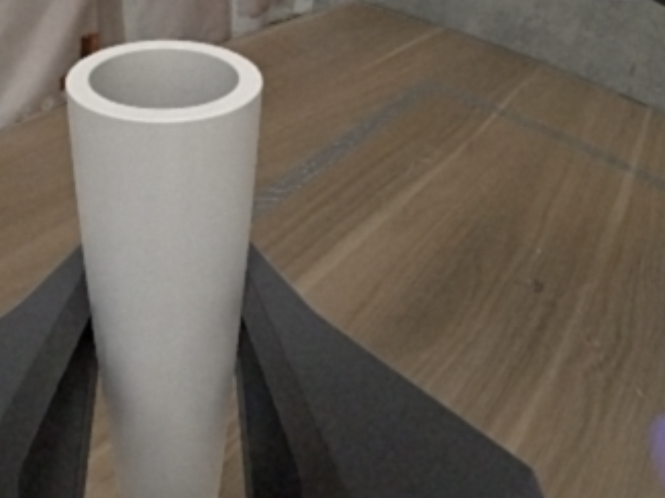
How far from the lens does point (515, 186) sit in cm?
55.3

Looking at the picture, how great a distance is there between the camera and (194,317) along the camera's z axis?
8.6cm

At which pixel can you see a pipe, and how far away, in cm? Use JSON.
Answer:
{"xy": [129, 154], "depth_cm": 6.6}

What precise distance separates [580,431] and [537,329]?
0.086 metres

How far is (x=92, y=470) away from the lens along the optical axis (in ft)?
0.909

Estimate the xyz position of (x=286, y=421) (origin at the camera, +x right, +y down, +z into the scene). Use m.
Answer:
(-0.005, 0.021, 0.071)

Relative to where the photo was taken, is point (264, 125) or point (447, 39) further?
point (447, 39)

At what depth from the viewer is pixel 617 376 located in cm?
38.6

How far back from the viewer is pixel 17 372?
0.059m

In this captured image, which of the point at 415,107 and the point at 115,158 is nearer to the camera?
the point at 115,158

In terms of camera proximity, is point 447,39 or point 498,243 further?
point 447,39

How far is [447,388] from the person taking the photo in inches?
14.20

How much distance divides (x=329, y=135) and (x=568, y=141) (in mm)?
282

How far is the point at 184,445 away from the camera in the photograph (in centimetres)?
10.8

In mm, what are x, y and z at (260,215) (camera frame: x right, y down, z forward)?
(-56, -26, 464)

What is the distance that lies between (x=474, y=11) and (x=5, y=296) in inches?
30.09

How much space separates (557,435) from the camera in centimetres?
34.3

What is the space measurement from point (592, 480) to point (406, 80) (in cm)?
51.8
